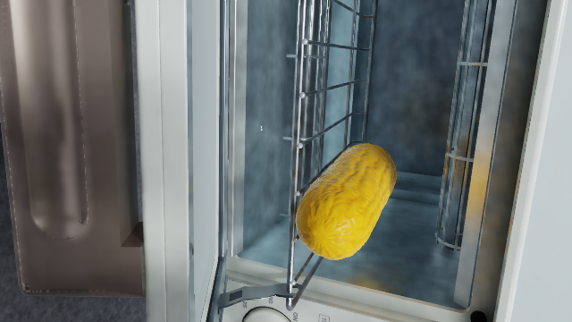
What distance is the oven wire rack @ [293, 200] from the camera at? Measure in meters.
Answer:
0.212 m
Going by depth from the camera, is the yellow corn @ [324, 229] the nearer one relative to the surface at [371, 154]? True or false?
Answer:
True
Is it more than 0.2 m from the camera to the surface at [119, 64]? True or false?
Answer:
False
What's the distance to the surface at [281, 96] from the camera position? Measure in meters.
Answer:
0.329 m
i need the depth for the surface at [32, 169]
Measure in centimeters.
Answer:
9.8 cm
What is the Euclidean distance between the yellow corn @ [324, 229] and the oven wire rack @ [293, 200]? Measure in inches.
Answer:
1.0 in
